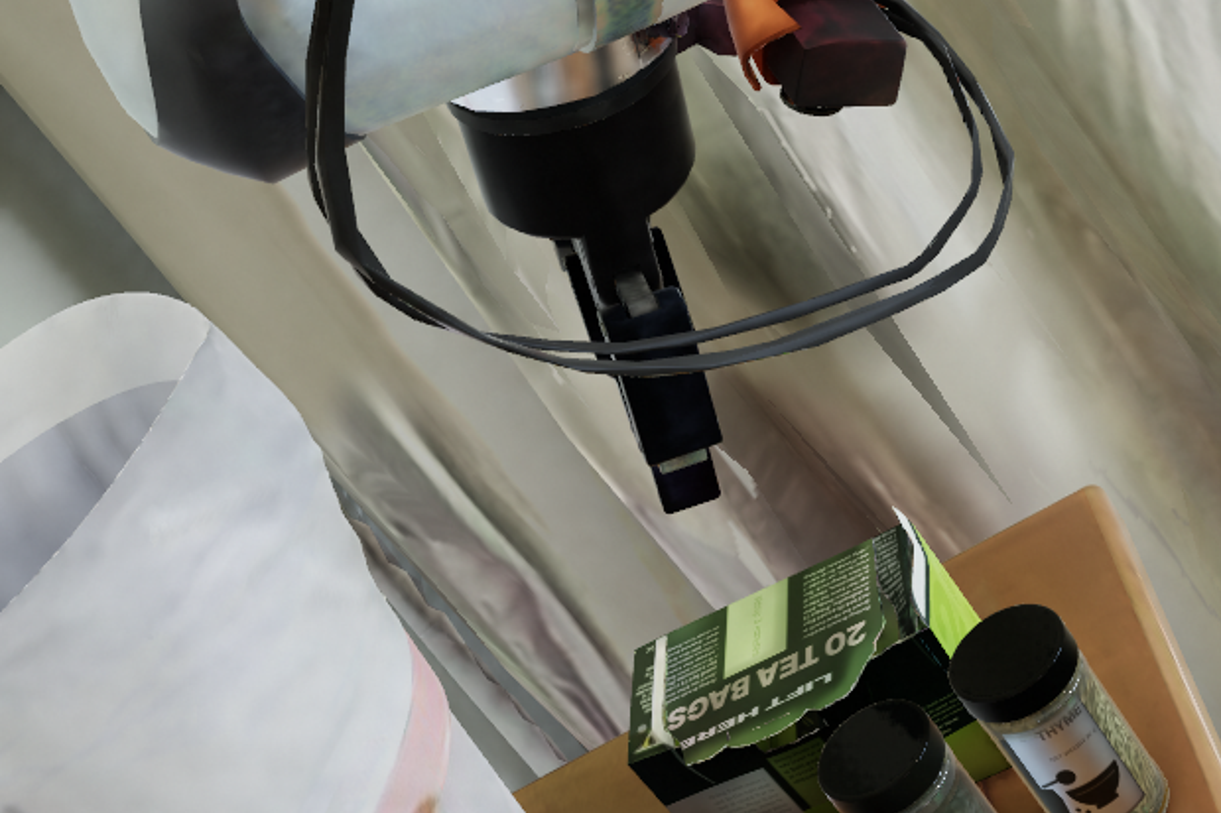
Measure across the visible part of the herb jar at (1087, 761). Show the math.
Actual size ≈ 4.3 cm
Edge pixels: (1034, 797), (1134, 730)
Size in the image = √((1134 − 1034)² + (797 − 730)²) = 120 px
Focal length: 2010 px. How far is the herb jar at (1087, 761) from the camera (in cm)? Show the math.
Depth = focal length × actual size / size in the image = 2010 × 4.3 / 120 = 72.0 cm
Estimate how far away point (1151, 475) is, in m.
1.45
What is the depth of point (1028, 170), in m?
1.34
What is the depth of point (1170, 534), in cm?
147.3
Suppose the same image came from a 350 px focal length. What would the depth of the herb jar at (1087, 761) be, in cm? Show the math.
Depth = focal length × actual size / size in the image = 350 × 4.3 / 120 = 12.5 cm
